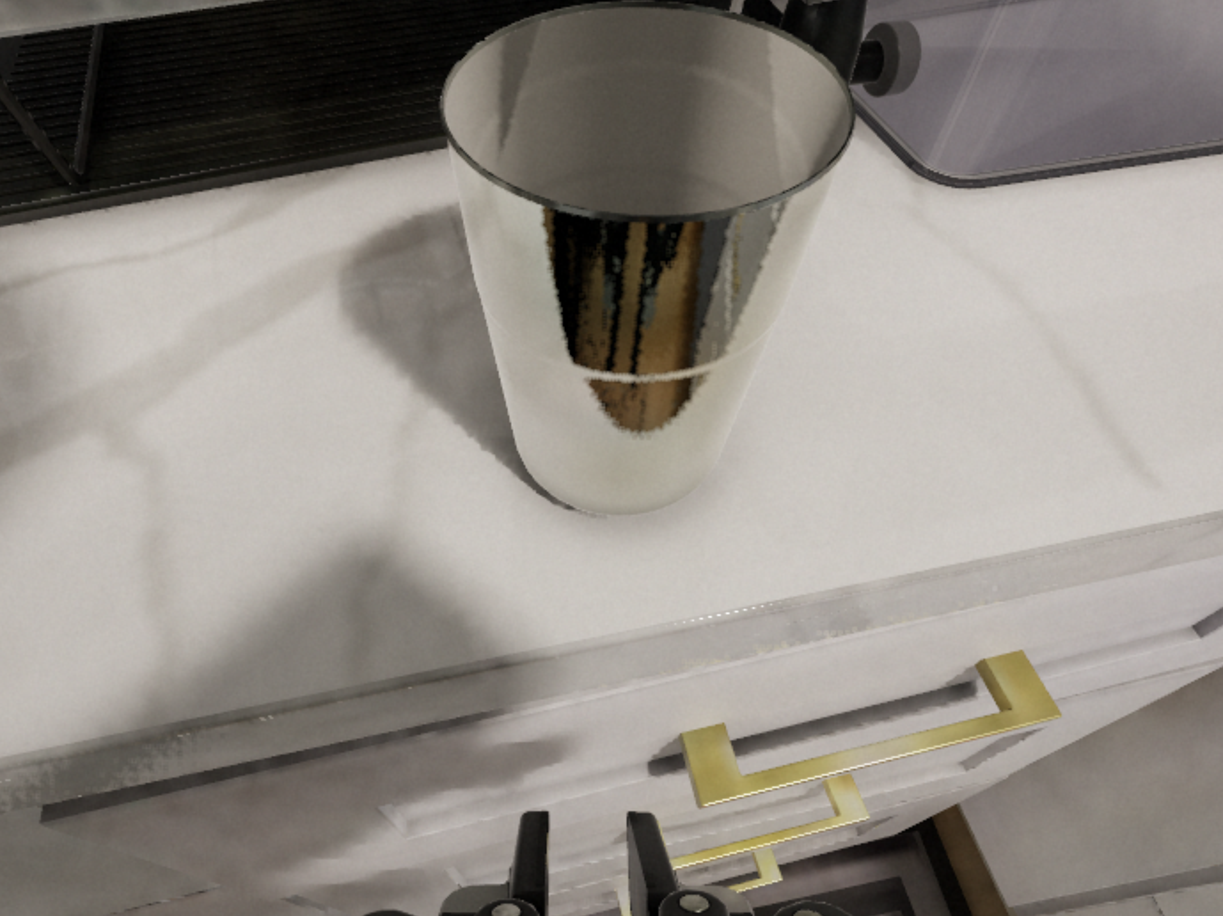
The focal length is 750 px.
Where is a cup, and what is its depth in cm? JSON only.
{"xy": [607, 178], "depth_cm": 17.3}
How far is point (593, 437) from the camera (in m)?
0.15
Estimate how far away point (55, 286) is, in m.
0.24
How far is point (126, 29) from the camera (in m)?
0.33
